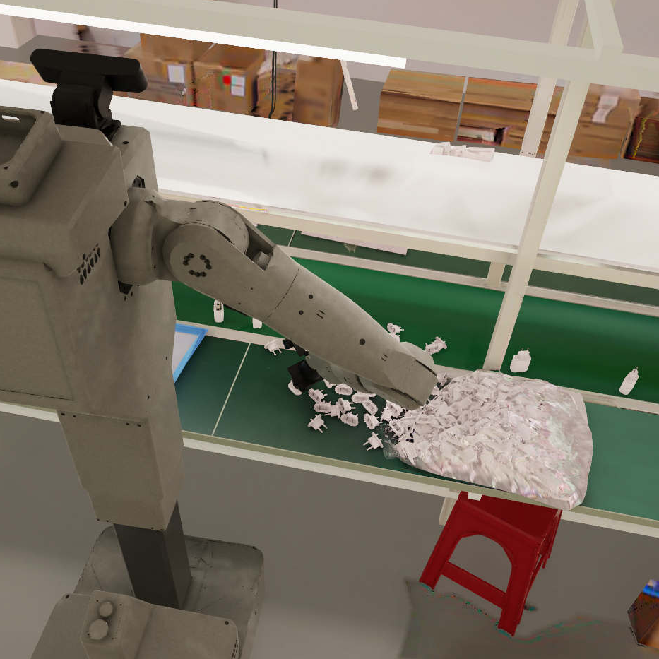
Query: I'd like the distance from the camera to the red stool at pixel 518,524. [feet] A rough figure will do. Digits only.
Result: 6
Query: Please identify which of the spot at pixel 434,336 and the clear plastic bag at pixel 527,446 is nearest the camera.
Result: clear plastic bag at pixel 527,446
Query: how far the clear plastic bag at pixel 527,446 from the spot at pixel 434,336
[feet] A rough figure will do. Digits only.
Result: 2
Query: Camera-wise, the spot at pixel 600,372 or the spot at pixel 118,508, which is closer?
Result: spot at pixel 118,508
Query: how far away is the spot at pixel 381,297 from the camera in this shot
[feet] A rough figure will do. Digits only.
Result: 7
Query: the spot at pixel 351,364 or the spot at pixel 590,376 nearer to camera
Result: spot at pixel 351,364
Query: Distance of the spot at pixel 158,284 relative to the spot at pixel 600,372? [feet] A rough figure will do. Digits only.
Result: 4
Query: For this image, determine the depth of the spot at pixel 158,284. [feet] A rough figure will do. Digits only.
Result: 4
